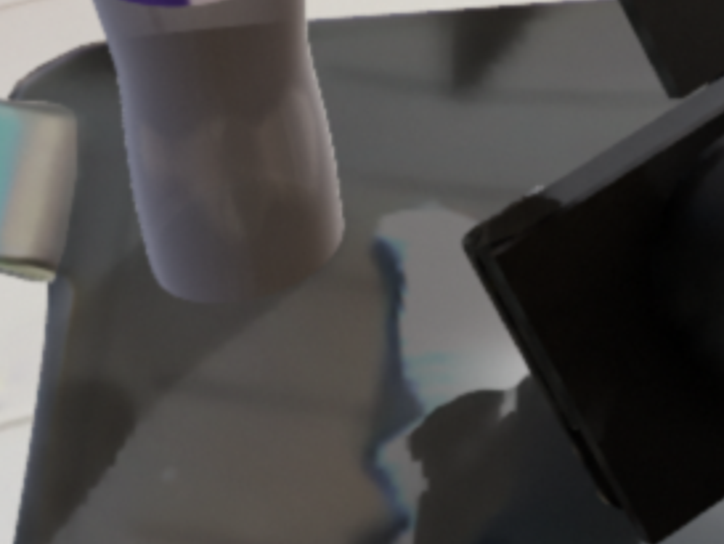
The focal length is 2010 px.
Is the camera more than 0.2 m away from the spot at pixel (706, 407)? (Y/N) Y
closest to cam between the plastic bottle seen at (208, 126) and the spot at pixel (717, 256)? I'd say the spot at pixel (717, 256).
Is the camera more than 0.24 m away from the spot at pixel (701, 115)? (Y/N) Y
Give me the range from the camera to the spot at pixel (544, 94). Estimated at 0.615 m.
